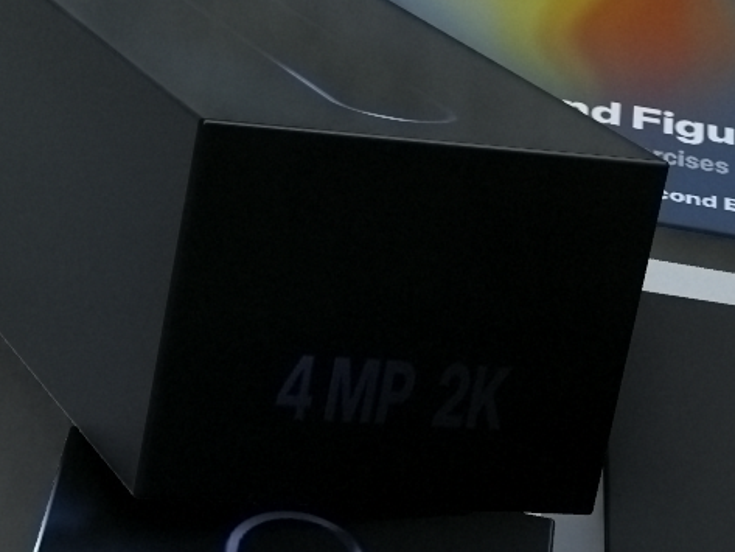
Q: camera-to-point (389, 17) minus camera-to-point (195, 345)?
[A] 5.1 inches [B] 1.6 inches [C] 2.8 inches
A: A
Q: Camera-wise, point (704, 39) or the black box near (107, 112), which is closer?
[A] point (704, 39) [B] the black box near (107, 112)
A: B
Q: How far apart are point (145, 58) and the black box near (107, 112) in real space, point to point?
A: 0.5 inches
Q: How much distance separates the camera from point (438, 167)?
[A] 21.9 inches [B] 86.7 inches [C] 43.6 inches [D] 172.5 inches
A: A
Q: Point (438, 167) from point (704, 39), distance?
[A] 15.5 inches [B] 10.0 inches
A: A
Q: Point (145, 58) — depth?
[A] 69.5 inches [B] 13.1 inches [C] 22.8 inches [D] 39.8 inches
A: C
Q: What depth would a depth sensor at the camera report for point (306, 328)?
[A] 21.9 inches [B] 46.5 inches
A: A
